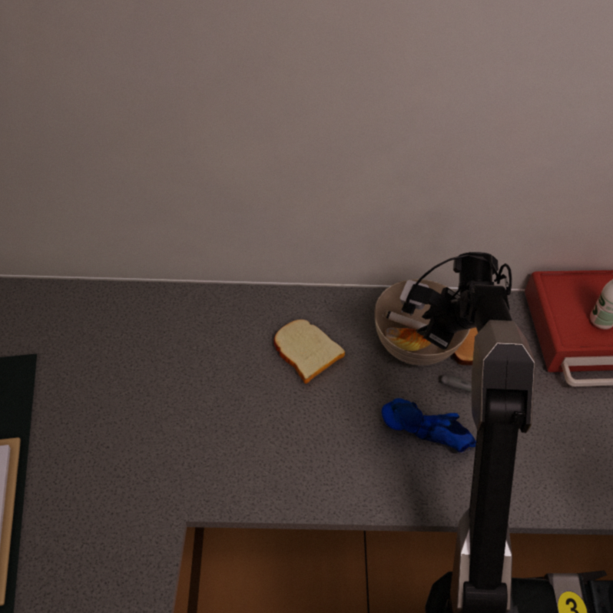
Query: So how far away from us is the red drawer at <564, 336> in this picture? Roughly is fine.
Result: 152 centimeters
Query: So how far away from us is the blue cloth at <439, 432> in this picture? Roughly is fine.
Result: 141 centimeters
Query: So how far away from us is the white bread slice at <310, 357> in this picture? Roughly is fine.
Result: 154 centimeters
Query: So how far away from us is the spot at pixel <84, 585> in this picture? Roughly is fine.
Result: 127 centimeters
